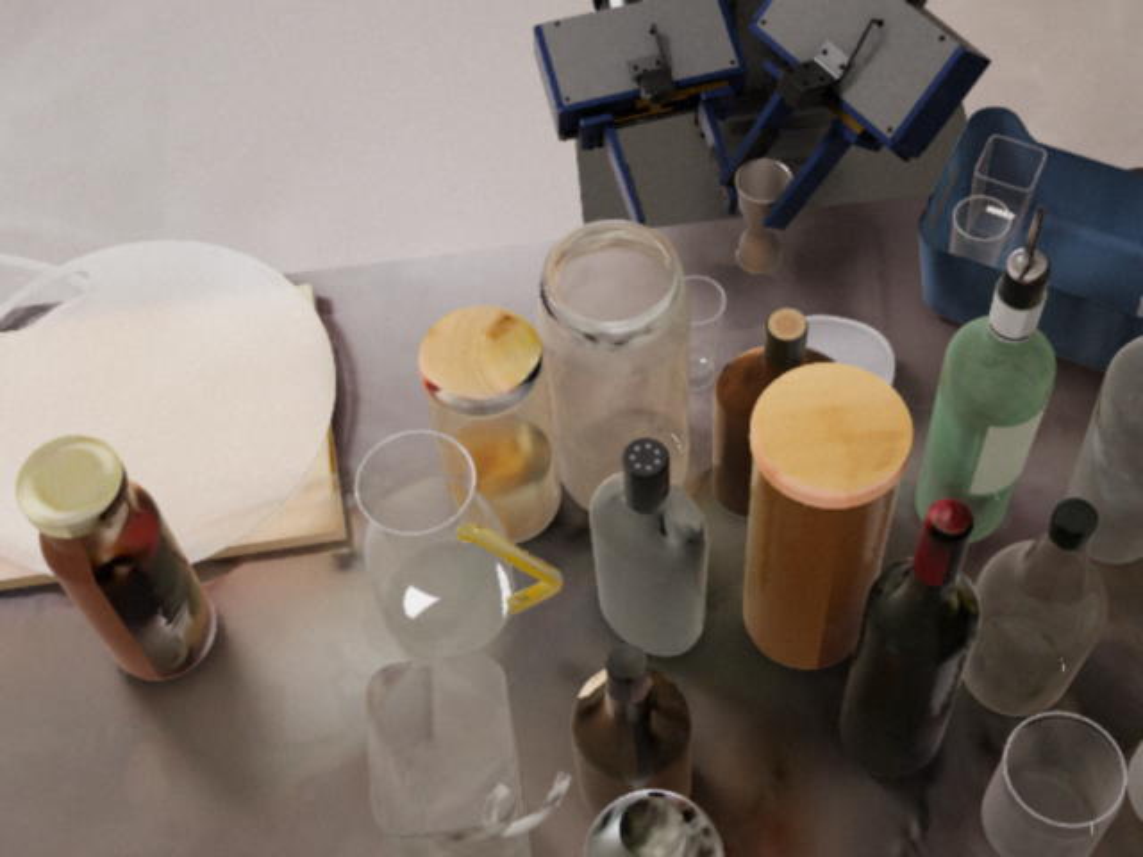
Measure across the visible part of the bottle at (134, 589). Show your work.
Actual size: about 8.1 cm
Edge pixels: (85, 618), (187, 559)
Apparent size = sqrt((187 - 85)^2 + (618 - 559)^2) = 118 px
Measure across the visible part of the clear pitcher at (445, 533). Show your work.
Actual size: about 10.4 cm
Edge pixels: (373, 589), (488, 501)
Apparent size = sqrt((488 - 373)^2 + (589 - 501)^2) = 145 px
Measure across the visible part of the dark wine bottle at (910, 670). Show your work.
Actual size: about 7.1 cm
Edge pixels: (853, 653), (960, 685)
Apparent size = sqrt((960 - 853)^2 + (685 - 653)^2) = 112 px
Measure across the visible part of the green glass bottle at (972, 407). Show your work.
Actual size: about 7.2 cm
Edge pixels: (935, 398), (1039, 424)
Apparent size = sqrt((1039 - 935)^2 + (424 - 398)^2) = 107 px
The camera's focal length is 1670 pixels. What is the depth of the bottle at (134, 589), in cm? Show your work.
Distance = focal length * actual size / apparent size = 1670 * 8.1 / 118 = 114.6 cm
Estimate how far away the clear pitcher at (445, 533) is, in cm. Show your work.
Distance = focal length * actual size / apparent size = 1670 * 10.4 / 145 = 119.8 cm
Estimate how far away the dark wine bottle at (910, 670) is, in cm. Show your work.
Distance = focal length * actual size / apparent size = 1670 * 7.1 / 112 = 105.9 cm
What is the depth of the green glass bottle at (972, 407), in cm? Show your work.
Distance = focal length * actual size / apparent size = 1670 * 7.2 / 107 = 112.4 cm
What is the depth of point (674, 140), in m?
2.21
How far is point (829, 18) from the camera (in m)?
1.17
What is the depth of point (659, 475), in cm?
107.1
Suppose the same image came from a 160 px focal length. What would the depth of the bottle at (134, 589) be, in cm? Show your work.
Distance = focal length * actual size / apparent size = 160 * 8.1 / 118 = 11.0 cm
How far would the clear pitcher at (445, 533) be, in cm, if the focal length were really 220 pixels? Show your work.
Distance = focal length * actual size / apparent size = 220 * 10.4 / 145 = 15.8 cm
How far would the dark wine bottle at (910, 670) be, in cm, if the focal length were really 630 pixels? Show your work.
Distance = focal length * actual size / apparent size = 630 * 7.1 / 112 = 39.9 cm
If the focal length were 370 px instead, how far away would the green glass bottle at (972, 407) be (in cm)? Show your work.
Distance = focal length * actual size / apparent size = 370 * 7.2 / 107 = 24.9 cm
